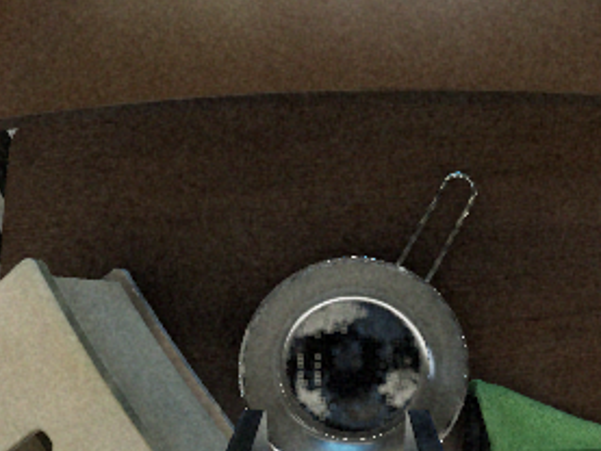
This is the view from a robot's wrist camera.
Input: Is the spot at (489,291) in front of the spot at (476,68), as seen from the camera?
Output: no
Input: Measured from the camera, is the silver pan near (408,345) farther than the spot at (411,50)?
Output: yes
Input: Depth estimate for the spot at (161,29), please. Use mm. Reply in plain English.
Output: The spot at (161,29) sits about 217 mm away.
